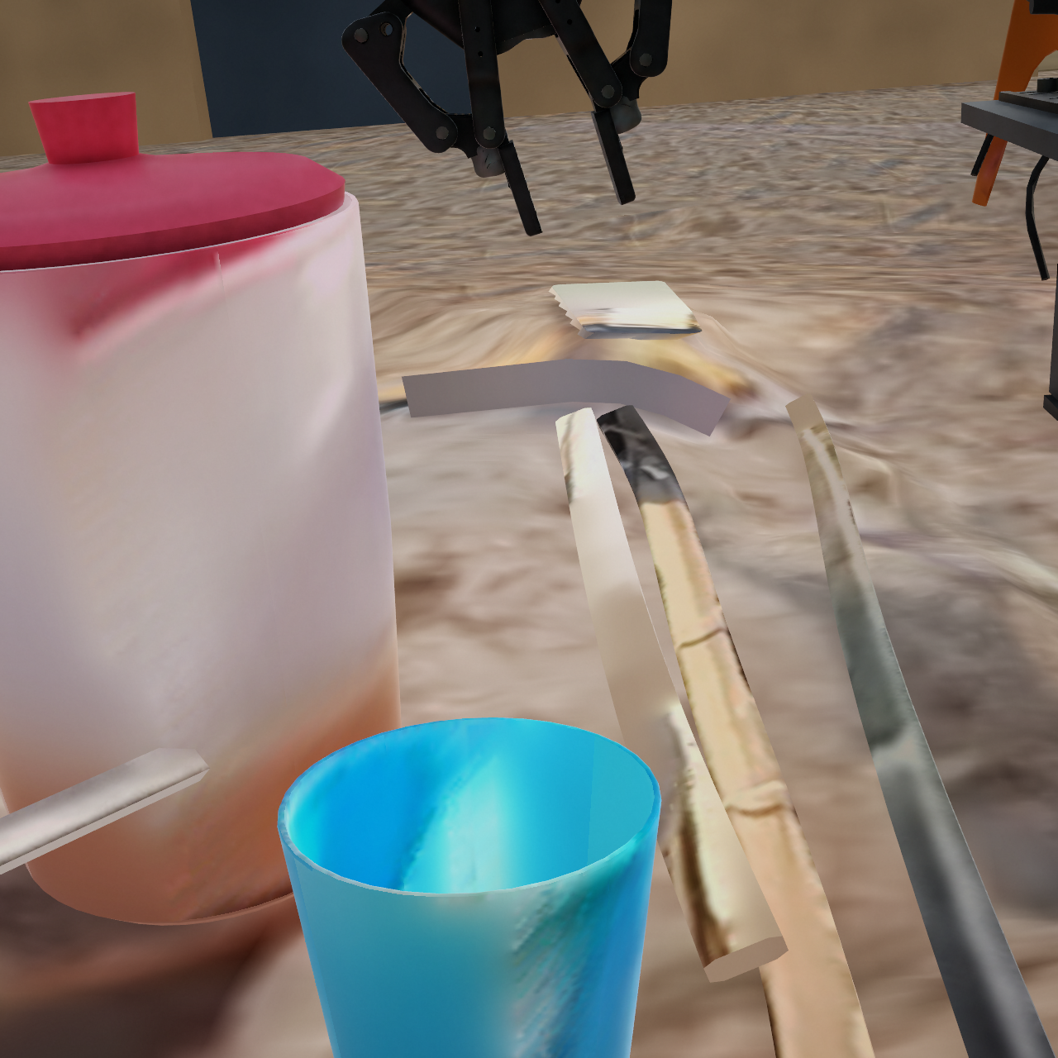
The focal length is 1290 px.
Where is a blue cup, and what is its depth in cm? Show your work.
Position in the image: (498, 900)
Endpoints: (292, 887), (650, 887)
Span in pixels = 650 - 292 = 358 px
Real span ≈ 6.6 cm
Distance = focal length * real span / span in pixels = 1290 * 6.6 / 358 = 23.8 cm
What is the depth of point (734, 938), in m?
0.334
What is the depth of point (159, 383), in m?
0.313
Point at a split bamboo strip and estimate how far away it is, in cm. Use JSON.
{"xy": [750, 798], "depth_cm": 40.7}
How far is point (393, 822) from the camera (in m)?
0.285
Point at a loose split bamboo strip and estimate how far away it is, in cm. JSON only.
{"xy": [725, 917], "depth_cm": 34.2}
